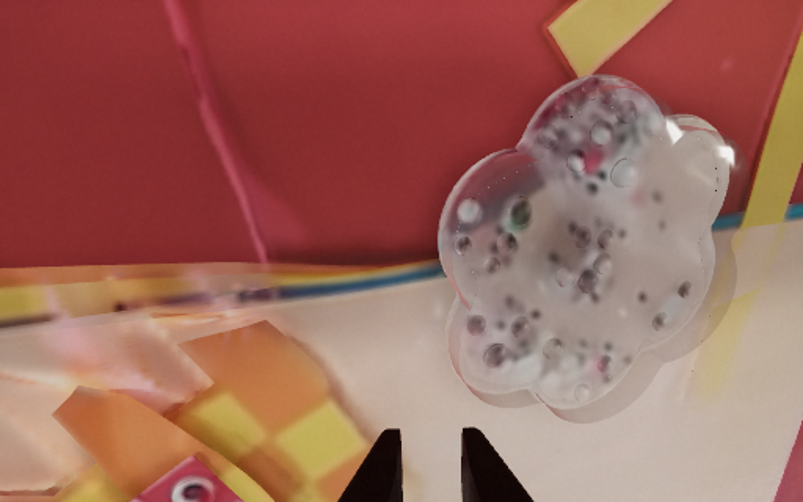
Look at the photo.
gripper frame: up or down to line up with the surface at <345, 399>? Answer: down
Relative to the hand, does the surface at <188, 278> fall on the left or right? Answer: left
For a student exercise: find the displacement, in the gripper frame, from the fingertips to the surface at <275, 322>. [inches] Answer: left: 2 inches, up: 0 inches, forward: 2 inches
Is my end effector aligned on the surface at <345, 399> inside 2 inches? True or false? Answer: true
